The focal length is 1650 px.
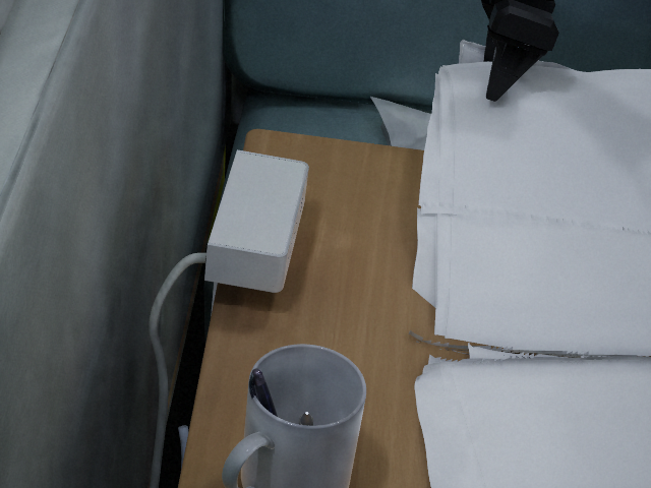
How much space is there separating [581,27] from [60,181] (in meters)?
1.064

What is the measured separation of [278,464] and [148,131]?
49.4 centimetres

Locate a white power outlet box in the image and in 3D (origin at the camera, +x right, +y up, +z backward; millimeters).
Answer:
(239,239), at (-75, 4, -1431)

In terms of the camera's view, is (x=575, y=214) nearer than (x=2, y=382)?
No

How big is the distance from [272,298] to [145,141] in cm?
23.3

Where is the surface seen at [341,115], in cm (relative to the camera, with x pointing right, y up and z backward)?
(2.1, 17.5, -223.5)

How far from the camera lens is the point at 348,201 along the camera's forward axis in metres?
1.616

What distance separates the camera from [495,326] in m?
1.485

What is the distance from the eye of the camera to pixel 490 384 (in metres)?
1.434

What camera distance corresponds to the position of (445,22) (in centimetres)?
213.9

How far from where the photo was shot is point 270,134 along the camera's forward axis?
5.533 ft

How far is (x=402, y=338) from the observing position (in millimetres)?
1475

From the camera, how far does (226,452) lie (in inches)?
53.09

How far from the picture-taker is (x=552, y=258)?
1534 mm

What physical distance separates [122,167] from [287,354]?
309 mm

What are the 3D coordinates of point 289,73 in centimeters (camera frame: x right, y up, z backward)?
(-4.8, 22.9, -221.1)

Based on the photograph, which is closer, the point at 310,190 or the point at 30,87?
the point at 30,87

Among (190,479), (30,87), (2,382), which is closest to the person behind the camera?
(2,382)
